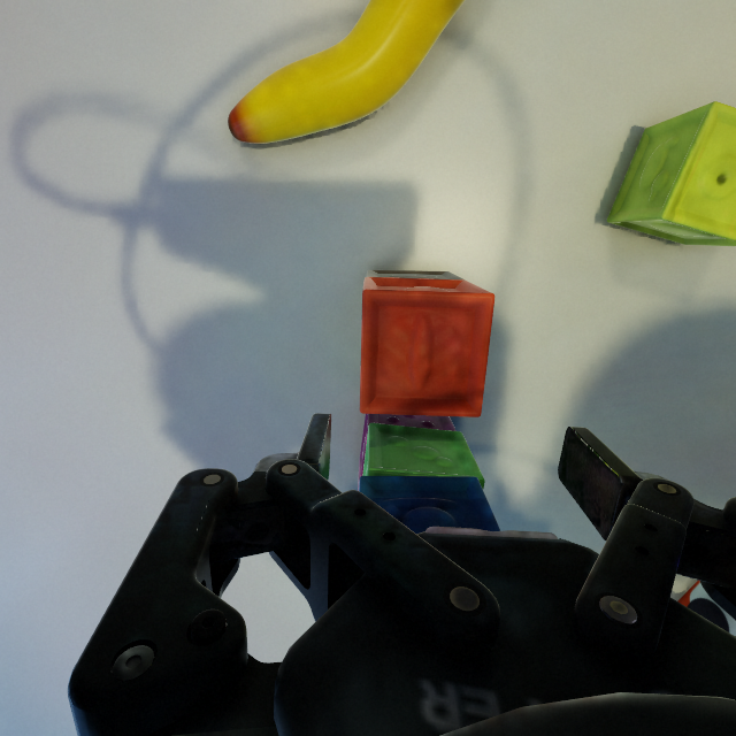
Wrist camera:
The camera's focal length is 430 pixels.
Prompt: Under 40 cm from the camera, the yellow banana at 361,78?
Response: Yep.

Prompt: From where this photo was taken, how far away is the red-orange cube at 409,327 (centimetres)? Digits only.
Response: 17.7

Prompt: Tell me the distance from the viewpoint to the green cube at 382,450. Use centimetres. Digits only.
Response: 21.8

